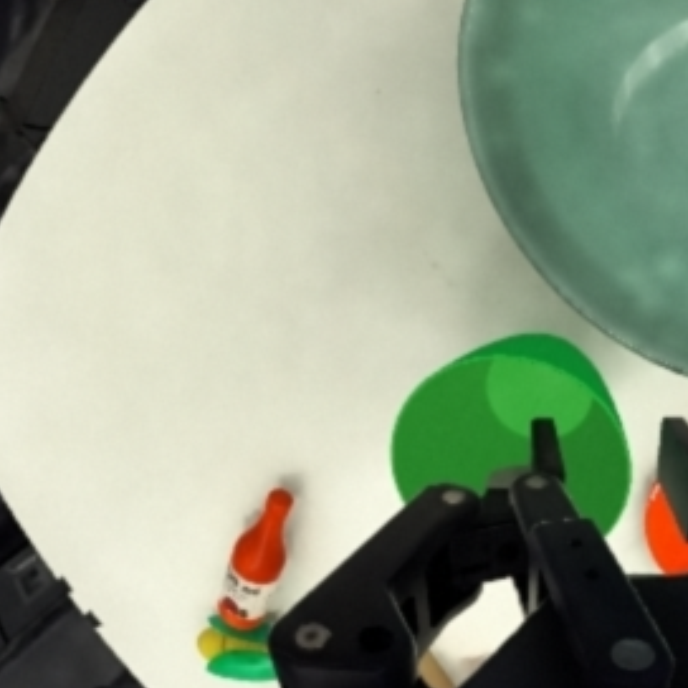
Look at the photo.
### Please report the distance between the lens and the spot at pixel (216, 403).
12.6 inches

### What's the distance from my viewpoint to the spot at pixel (150, 228)?
12.2 inches

### I need the actual distance from the spot at pixel (628, 29) to the spot at pixel (340, 173), not the on-screen one.
5.4 inches

### What's the distance from my viewpoint to the spot at pixel (676, 178)?
7.0 inches

### The spot at pixel (628, 29) — depth?
6.6 inches

### Which lies at the greater depth: the spot at pixel (340, 173) or the spot at pixel (26, 92)?
The spot at pixel (26, 92)

